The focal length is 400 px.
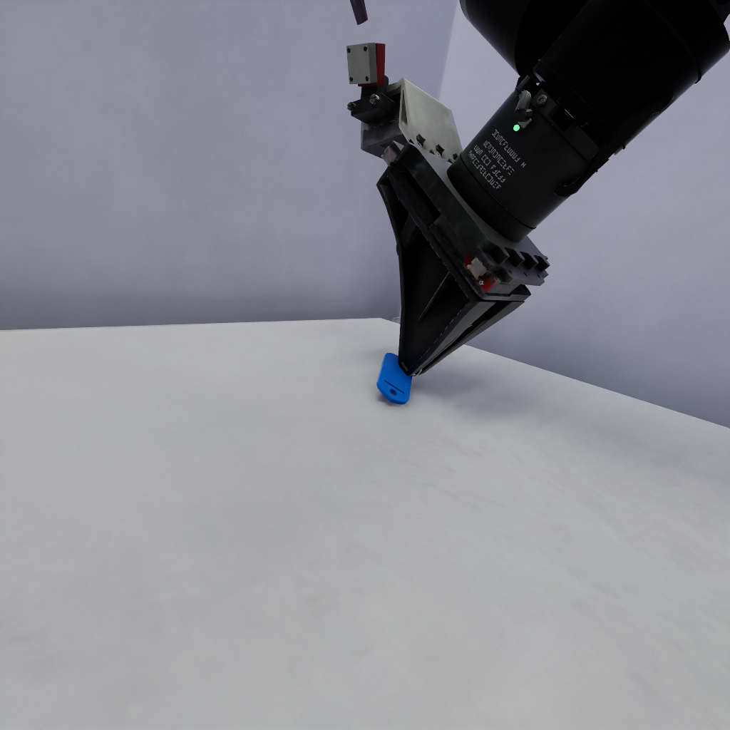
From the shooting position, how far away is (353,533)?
130 millimetres

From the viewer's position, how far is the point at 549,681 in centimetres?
9.3

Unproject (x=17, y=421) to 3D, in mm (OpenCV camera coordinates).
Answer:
(-139, 23, 161)

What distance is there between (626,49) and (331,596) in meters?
0.219

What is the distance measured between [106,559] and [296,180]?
37.8cm

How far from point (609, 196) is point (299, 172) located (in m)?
0.309

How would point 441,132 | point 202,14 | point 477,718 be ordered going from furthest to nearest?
point 202,14
point 441,132
point 477,718

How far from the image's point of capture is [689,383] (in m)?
0.374

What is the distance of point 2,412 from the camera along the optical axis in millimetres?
166

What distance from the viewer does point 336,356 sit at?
1.056ft

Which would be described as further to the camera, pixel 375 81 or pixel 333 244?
pixel 333 244

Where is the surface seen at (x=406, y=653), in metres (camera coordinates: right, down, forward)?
(0.010, 0.068, 0.095)

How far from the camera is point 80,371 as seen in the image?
0.711ft

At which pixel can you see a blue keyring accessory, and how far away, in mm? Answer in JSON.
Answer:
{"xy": [393, 373], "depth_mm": 259}

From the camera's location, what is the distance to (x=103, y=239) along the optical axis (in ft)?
0.990

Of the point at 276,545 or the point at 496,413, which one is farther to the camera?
the point at 496,413

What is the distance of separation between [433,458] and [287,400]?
8.7 centimetres

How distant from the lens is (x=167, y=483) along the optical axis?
0.458 feet
